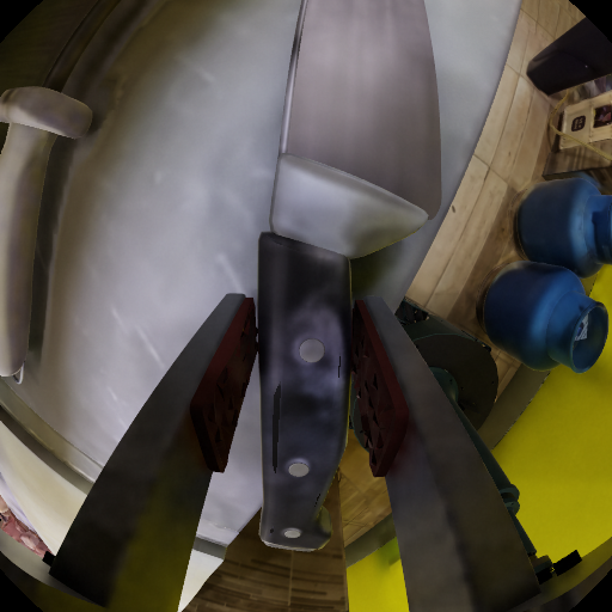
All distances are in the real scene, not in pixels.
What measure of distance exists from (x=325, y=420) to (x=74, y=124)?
0.13 m

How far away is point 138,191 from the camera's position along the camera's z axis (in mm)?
81

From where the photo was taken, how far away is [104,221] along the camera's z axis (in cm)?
8.4

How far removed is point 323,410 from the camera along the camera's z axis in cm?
6.6

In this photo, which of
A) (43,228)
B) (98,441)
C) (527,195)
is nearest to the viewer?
(43,228)

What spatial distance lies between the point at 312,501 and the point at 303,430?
30 mm

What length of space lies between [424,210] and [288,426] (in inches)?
2.56

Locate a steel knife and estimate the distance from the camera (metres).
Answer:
(356, 201), 0.058 metres

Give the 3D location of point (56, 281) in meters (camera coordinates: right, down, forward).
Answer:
(-0.113, -0.011, 0.090)

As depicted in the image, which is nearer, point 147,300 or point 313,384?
point 313,384

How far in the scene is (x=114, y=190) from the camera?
8.1cm

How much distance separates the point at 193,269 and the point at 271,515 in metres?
0.09

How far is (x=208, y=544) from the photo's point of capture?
0.427 feet

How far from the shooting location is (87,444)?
113 millimetres

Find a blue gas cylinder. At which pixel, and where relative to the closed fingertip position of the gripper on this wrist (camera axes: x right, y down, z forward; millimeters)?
(519, 303), offset (632, -14, 581)

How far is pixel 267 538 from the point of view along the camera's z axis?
7.8 centimetres

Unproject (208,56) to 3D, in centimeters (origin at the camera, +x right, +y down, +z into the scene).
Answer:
(-3.6, -9.2, 6.9)

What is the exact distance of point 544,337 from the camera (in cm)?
58.9

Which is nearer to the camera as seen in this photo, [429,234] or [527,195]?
[429,234]
